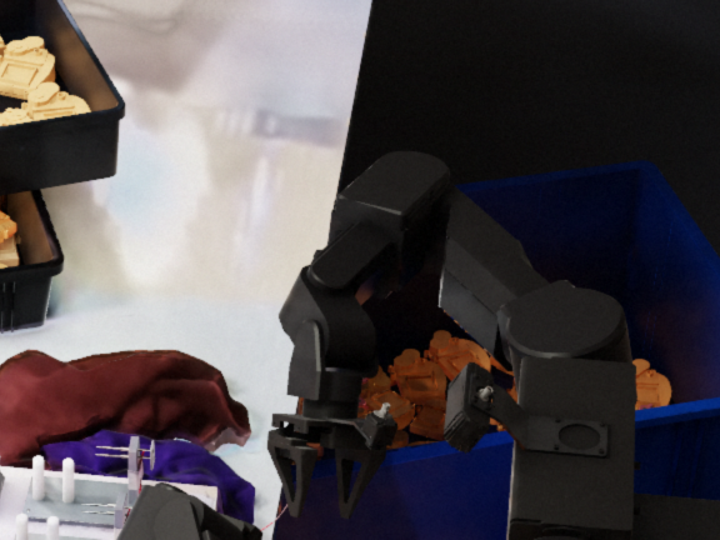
(1) Is the yellow plastic housing near column 24, row 76 set back farther from the camera than the surface at column 485, row 404? Write 1 for yes and 0 for no.
Solution: 1
(2) Is the surface at column 45, row 69 set back farther from the camera than the surface at column 481, row 199? Write 1 for yes and 0 for no.
Solution: 0
(3) Is the surface at column 554, row 311 set back farther from the camera than the surface at column 11, row 39? Write 1 for yes and 0 for no.
Solution: 0
